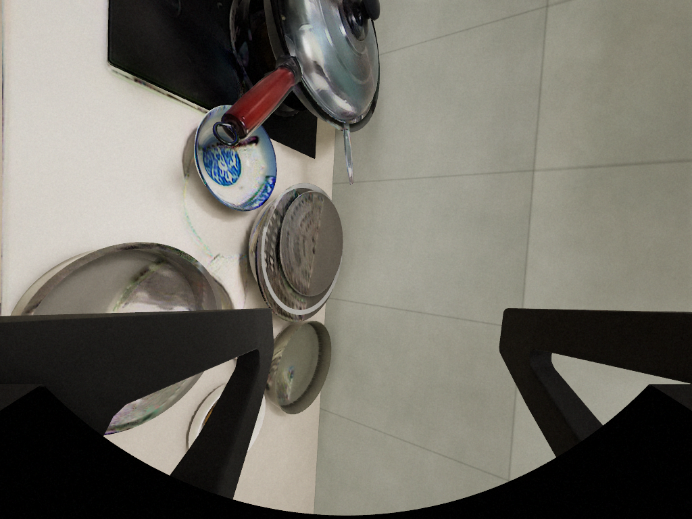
1. Okay, the round dish near column 298, row 346 versus the round plate near column 272, row 274: which one's closer to the camera? Reply in plain English.
The round plate is in front.
2. How far into the scene is the metal wok lid near column 330, row 26, counting from the camera? Answer in centimeters. Reply in plain English.
The depth is 45.2 cm.
3. how far the metal wok lid near column 330, row 26 from the round dish near column 298, row 346
Answer in centimeters. Reply in plain English.
approx 61.7 cm
4. Does the surface at column 551, row 6 appear closer to the camera than the surface at column 681, row 126 in this picture? Yes or no?
No.
5. Calculate the distance from the round plate near column 272, row 274 to the surface at column 457, row 121. Answer in centimeters. Reply in plain English.
Estimated: 49.4 cm.
6. In the actual world, the surface at column 320, row 267 is how far from the surface at column 681, row 126? Answer in centimeters. Reply in plain English.
Approximately 64.0 cm.
7. Work out whether the surface at column 457, row 121 or the surface at column 536, row 327 is the more distant one. Reply in plain English.
That would be the surface at column 457, row 121.
